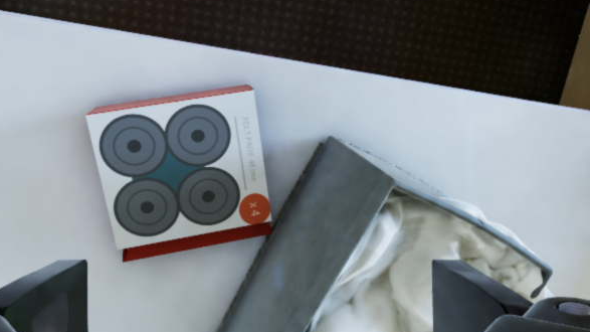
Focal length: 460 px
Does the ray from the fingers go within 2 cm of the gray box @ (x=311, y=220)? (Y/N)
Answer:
N
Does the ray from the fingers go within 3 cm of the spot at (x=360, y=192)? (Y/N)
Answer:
N
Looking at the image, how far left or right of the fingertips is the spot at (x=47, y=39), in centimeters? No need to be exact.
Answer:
17 cm to the left, roughly.
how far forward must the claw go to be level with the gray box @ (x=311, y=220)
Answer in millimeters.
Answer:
Estimated 223 mm.
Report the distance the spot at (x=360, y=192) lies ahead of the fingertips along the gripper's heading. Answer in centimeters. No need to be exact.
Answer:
Looks like 18 cm.
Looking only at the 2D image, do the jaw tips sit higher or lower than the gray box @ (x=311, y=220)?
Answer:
In the 2D image, the jaw tips appear lower than the gray box @ (x=311, y=220).
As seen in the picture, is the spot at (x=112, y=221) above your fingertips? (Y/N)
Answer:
Y.
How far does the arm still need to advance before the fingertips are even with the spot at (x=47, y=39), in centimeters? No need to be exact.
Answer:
About 23 cm.
